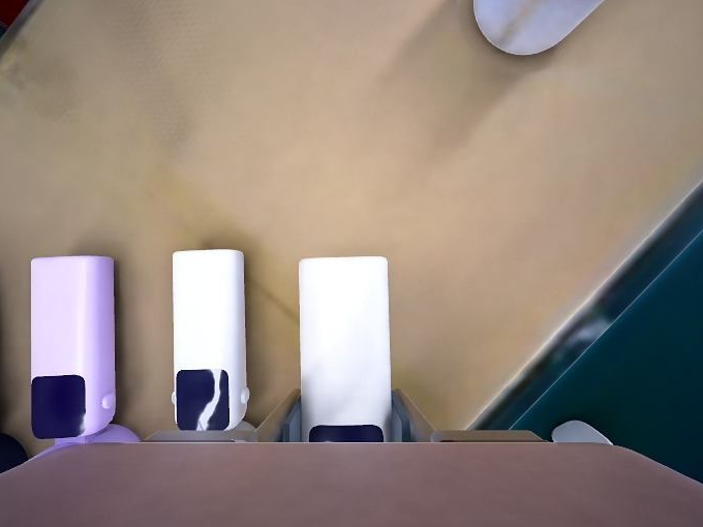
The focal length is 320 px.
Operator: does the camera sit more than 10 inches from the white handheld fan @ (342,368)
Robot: no
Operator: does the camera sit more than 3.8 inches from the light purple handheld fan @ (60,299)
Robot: yes
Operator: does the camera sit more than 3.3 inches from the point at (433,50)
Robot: yes
